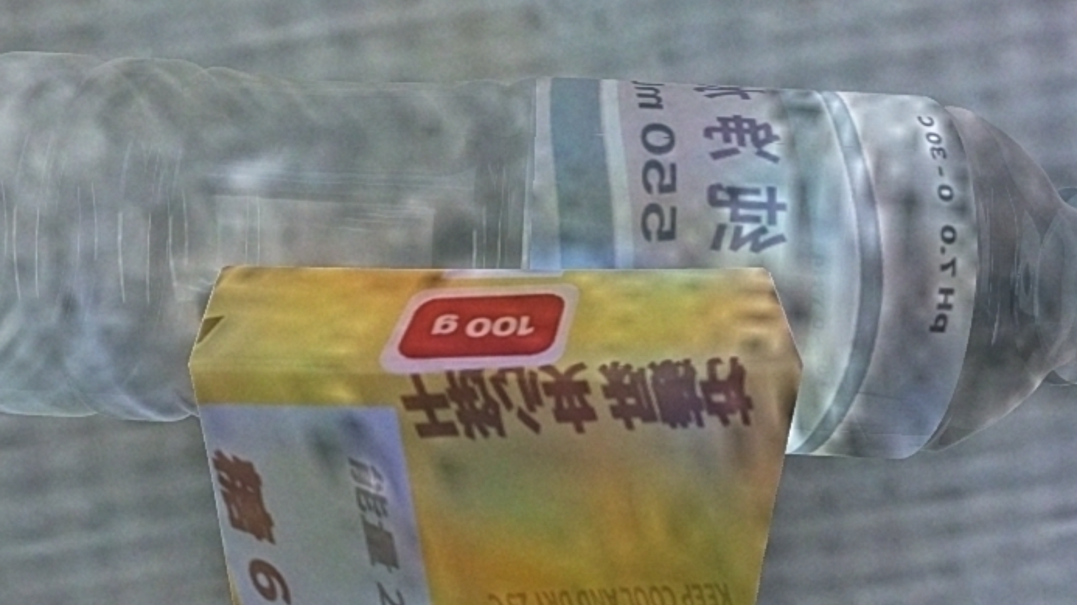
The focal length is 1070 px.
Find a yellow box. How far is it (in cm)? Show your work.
Location: (411, 500)
Opposite edges: (222, 537), (767, 537)
Size in pixels = 767 − 222 = 545 px
Real size ≈ 6.9 cm
Distance = focal length × real size / size in pixels = 1070 × 6.9 / 545 = 13.5 cm
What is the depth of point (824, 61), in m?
0.20
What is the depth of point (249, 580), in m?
0.14
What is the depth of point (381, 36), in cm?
19.5
